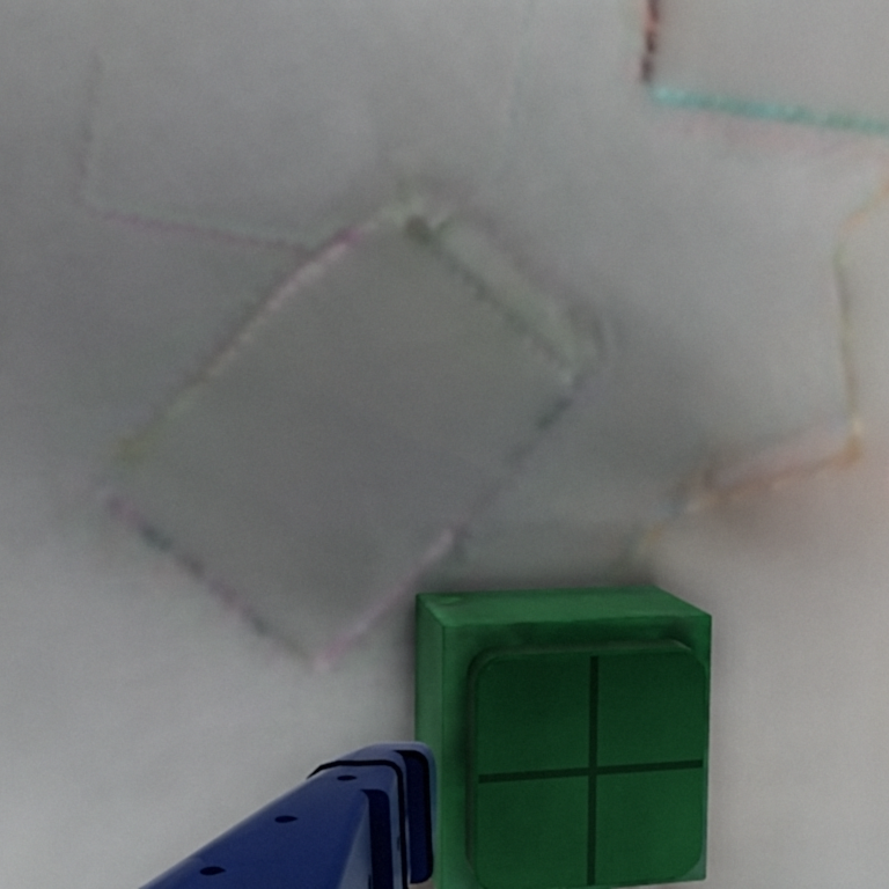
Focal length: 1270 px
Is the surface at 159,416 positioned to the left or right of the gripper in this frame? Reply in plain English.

To reach the surface at 159,416, the hand has to go left.

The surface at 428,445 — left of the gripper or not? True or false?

True.

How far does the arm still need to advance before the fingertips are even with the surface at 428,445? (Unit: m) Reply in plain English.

The remaining forward travel before the fingers are even with the surface at 428,445 is 0.04m.

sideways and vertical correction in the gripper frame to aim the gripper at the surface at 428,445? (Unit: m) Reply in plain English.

The sideways and vertical offset from the gripper's axis to the surface at 428,445 is 0.02m left and 0.03m up.

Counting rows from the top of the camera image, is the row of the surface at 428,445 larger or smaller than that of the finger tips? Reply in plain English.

The row number is smaller for the surface at 428,445.

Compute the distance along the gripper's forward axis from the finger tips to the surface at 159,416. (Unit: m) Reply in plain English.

The remaining forward travel before the fingers are even with the surface at 159,416 is 0.03m.

